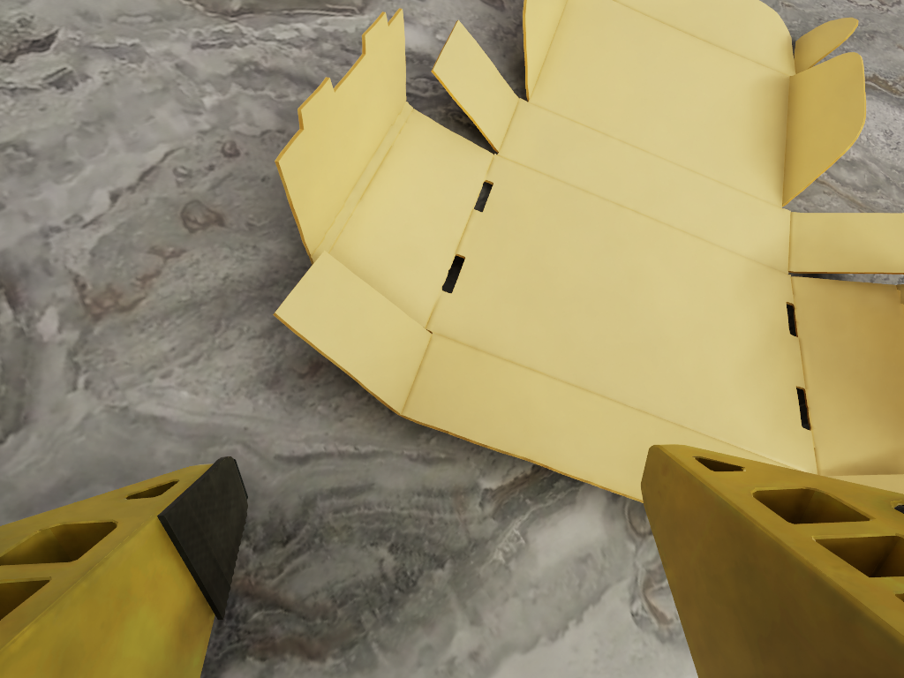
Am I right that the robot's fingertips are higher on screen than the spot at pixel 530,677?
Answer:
yes
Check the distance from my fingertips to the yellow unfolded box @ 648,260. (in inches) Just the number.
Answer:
6.2
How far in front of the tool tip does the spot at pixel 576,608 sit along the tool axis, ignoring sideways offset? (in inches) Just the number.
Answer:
0.9
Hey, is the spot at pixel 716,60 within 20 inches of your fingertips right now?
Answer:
yes
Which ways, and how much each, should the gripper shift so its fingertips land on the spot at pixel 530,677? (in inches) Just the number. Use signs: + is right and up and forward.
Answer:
+1.0, -3.7, +0.3
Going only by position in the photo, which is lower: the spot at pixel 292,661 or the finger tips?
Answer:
the spot at pixel 292,661
